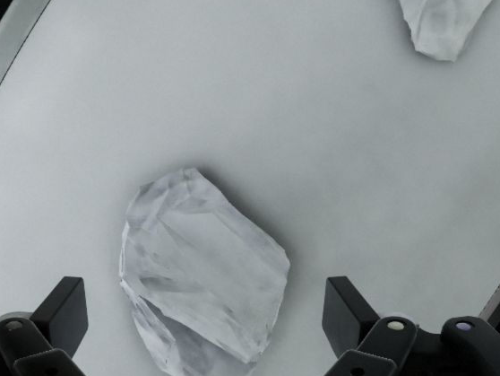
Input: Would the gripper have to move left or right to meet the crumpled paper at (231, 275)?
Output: Right.
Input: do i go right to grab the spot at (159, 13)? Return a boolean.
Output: False
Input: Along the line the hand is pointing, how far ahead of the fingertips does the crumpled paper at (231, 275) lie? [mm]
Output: Approximately 13 millimeters.
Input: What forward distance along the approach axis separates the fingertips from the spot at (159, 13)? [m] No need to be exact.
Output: Approximately 0.05 meters.
